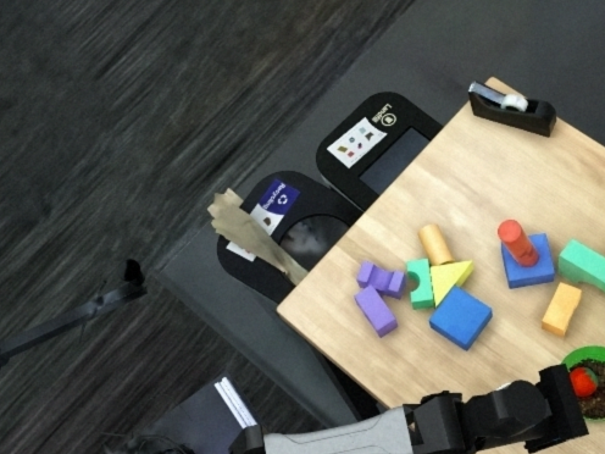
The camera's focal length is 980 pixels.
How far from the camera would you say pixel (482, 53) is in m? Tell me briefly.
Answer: It's roughly 3.00 metres from the lens.
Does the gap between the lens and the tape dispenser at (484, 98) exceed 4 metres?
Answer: No
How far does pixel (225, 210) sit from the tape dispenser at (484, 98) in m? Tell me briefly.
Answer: My estimate is 0.80 metres.
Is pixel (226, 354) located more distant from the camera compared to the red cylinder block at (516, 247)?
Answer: Yes
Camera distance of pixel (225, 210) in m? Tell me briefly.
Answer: It's 2.34 metres away.
